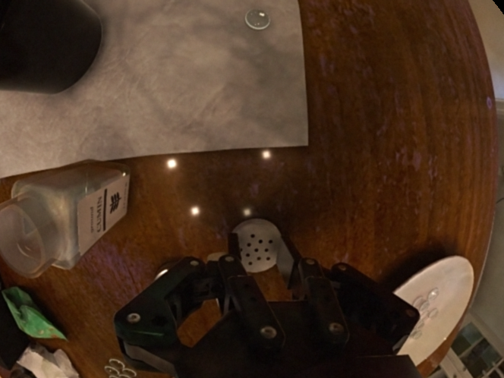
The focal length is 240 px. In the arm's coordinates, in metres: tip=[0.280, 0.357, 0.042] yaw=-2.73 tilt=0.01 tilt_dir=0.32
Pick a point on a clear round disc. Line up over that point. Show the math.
Clear round disc: at (259, 23)
Going straight down, the gripper lands at: (253, 235)
Error right in the image: about -0.011 m, ignoring height (the point only appears right of the landing spot because of the viewpoint)
Error up in the image: about 0.159 m
Image right, in the arm's axes = (cos(yaw), sin(yaw)) = (cos(-2.73), sin(-2.73)) = (-0.916, -0.400)
Image up, in the arm's axes = (-sin(yaw), cos(yaw)) = (0.400, -0.916)
Move = error right * image right + error up * image up = -0.011 * (-0.916, -0.400) + 0.159 * (0.400, -0.916) = (0.074, -0.141) m
Target = tip + move = (0.280, 0.357) + (0.074, -0.141) = (0.354, 0.216) m
Length of the move = sqrt(0.074^2 + (-0.141)^2) = 0.159 m
Lined up to begin with (within 0.02 m)? 0.159 >= 0.02, so no
